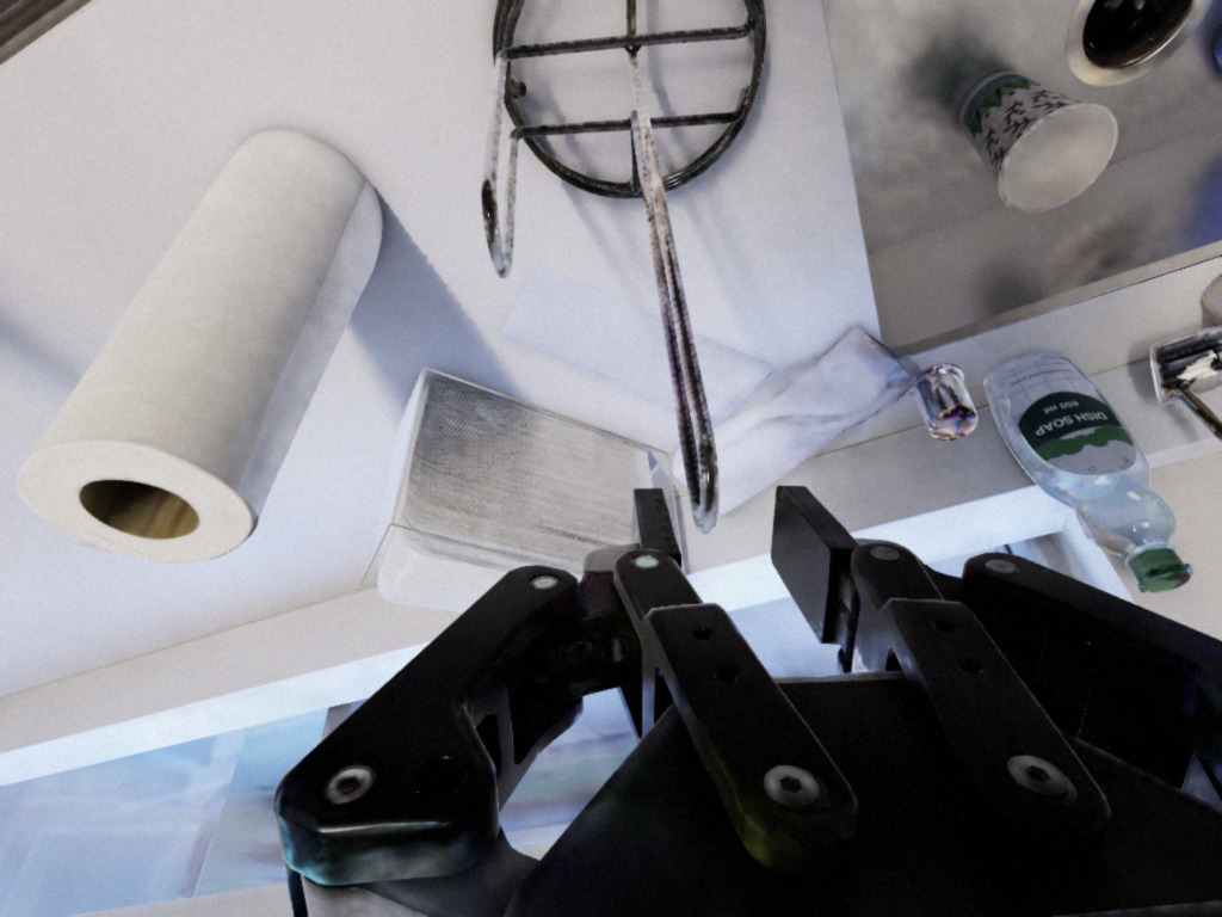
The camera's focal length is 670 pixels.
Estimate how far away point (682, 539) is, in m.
0.716
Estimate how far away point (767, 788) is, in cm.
6.6
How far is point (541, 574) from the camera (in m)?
0.117
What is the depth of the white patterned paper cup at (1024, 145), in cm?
56.4
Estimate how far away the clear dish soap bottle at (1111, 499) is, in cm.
53.8
